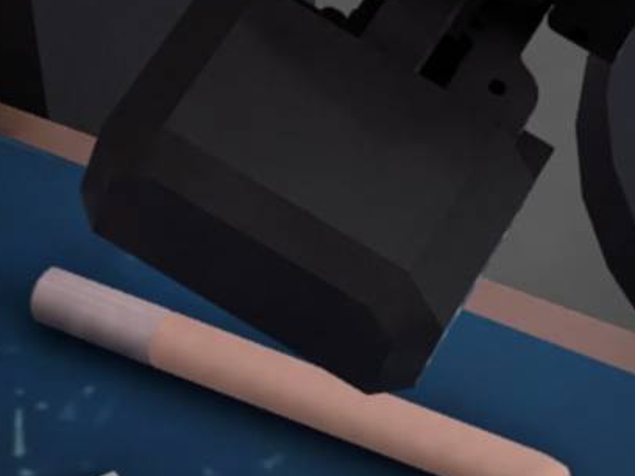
How far back from the lens is pixel (x=334, y=428)? A rough figure will do.
Answer: around 74 cm
Pixel (x=248, y=216) or pixel (x=27, y=223): which one is farther away from the camera?
Answer: pixel (x=27, y=223)
Compute the norm of the vector from pixel (x=27, y=223) to the peach marker at pixel (x=525, y=473). A rough figure will do.
Answer: around 13 cm
what is distance of the peach marker at pixel (x=525, y=473) to the camera
A rough figure will do.
Answer: around 73 cm
What is the depth value of pixel (x=63, y=369)? A rough figure will do.
Answer: around 76 cm
